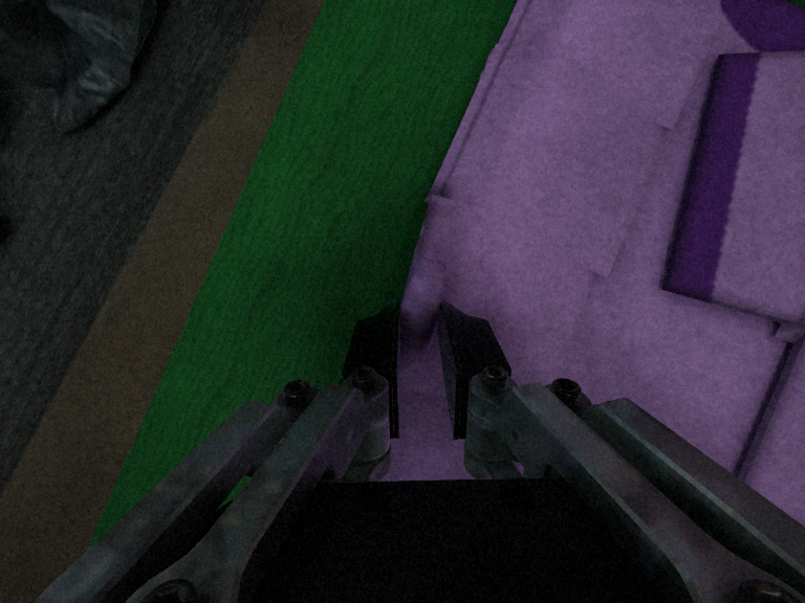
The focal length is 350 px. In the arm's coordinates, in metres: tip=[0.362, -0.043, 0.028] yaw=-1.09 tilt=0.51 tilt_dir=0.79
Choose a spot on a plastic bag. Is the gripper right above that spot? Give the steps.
Plastic bag: pixel (100, 36)
Spot straight below the gripper: (427, 308)
Offset right in the picture: about -0.292 m
Offset up in the picture: about 0.249 m
Picture right, in the arm's axes = (cos(yaw), sin(yaw)) = (cos(-1.09), sin(-1.09)) = (0.462, -0.887)
Picture up, in the arm's axes = (-sin(yaw), cos(yaw)) = (0.887, 0.462)
Move = offset right * picture right + offset up * picture up = -0.292 * (0.462, -0.887) + 0.249 * (0.887, 0.462) = (0.086, 0.374) m
Target = tip + move = (0.362, -0.043) + (0.086, 0.374) = (0.448, 0.331) m
Distance to move = sqrt(0.086^2 + 0.374^2) = 0.384 m
Lined up (within 0.02 m)? 0.384 >= 0.02, so no
